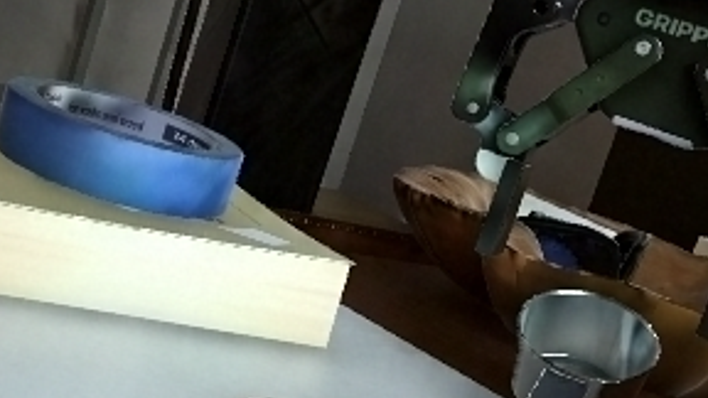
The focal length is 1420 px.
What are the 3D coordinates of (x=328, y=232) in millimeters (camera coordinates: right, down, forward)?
(-14, 18, 754)

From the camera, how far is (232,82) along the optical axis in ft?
2.963

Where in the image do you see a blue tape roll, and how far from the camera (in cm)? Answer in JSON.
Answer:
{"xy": [106, 156], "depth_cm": 50.1}

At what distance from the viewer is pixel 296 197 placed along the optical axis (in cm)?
94.9

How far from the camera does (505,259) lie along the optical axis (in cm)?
61.0

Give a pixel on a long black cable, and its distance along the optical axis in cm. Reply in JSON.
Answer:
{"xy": [185, 25], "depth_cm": 83.6}

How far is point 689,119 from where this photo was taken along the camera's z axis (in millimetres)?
514

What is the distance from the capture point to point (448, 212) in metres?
0.702

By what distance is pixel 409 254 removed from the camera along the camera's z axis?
798 mm

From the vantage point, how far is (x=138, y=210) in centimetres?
51.0

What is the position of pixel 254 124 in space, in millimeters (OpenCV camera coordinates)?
(-64, -48, 919)

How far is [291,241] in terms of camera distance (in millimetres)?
538

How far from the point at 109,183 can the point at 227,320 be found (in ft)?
0.212

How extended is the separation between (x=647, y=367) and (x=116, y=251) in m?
0.204
